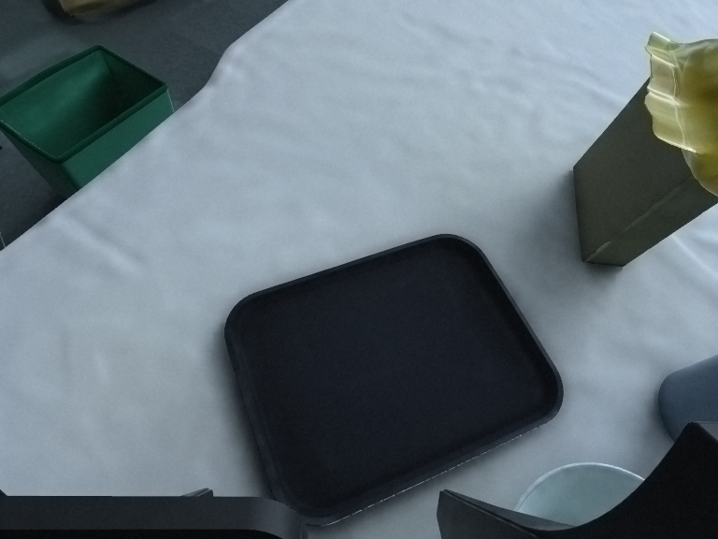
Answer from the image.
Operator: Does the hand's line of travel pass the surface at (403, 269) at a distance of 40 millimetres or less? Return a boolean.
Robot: false
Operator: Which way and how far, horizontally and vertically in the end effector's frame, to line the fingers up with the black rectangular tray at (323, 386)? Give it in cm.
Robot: left: 0.8 centimetres, then down: 5.9 centimetres
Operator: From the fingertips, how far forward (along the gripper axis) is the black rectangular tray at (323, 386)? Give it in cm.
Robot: 13.9 centimetres
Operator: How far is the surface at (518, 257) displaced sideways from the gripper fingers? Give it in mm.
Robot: right: 152 millimetres
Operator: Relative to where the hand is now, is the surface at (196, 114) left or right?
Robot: left
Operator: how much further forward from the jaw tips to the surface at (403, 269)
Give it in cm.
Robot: 21.2 centimetres
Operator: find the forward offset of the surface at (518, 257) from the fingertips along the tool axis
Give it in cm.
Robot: 23.1 centimetres
